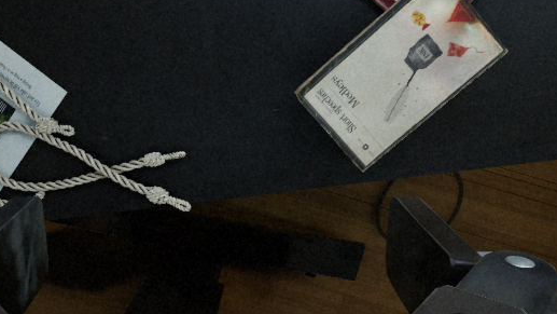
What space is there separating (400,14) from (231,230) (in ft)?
2.105

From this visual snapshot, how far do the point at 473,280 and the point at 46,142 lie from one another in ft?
2.123

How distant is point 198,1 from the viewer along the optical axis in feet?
2.013

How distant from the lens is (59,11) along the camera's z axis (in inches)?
24.21

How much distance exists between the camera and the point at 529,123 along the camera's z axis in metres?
0.640

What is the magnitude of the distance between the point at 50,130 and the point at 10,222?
0.566 meters

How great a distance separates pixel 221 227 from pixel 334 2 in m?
0.569

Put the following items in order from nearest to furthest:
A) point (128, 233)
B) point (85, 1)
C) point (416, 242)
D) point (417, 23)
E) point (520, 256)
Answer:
point (520, 256) < point (416, 242) < point (417, 23) < point (85, 1) < point (128, 233)

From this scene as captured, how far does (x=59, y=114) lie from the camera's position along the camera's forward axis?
63.7 centimetres

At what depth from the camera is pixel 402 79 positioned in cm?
53.1

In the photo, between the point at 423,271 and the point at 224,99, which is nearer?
the point at 423,271

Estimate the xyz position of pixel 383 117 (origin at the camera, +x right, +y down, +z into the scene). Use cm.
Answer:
(10.2, -3.9, 53.8)

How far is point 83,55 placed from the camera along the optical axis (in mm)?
624

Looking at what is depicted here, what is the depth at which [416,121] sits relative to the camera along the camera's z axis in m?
0.539

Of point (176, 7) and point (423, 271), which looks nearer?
point (423, 271)

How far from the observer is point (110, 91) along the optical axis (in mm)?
632

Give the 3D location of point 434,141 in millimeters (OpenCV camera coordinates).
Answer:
(182, -17, 644)
